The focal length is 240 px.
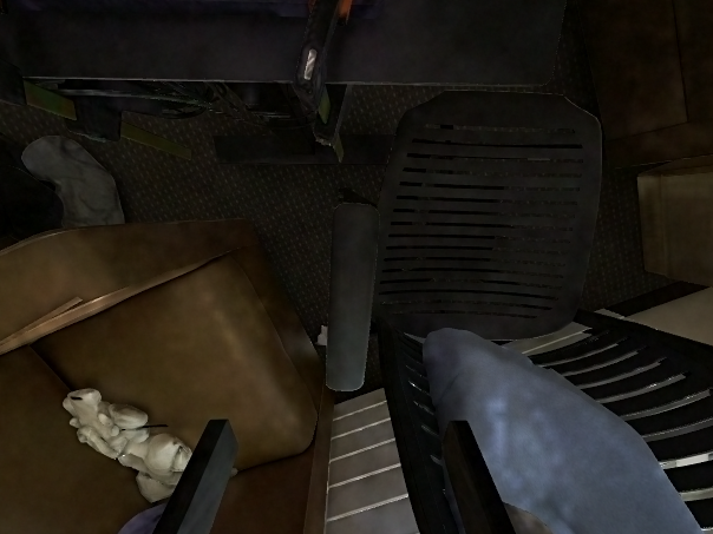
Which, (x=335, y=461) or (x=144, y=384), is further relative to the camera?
(x=335, y=461)

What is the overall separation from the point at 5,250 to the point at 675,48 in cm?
132.5

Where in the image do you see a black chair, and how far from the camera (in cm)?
(445, 243), 54.2 cm

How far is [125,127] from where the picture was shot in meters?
0.284

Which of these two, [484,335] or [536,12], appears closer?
[536,12]

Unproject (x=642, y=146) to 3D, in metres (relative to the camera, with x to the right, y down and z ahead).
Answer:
(0.850, -0.358, 0.754)

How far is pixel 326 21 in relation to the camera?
0.158m

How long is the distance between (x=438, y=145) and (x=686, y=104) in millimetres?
711

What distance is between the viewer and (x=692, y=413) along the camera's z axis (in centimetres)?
30.9

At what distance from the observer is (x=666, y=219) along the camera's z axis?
2.931 ft

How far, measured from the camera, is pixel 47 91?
206mm

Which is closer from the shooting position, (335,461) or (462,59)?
(462,59)

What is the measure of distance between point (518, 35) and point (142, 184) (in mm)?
1156

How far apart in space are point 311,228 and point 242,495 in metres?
0.813

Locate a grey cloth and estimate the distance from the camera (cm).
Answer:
(100,203), 83.5 cm

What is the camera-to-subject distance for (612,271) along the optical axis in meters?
1.043

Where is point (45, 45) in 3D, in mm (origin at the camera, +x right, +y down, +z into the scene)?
(-247, -176, 186)

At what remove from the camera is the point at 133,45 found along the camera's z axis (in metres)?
0.189

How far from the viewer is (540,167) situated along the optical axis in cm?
48.3
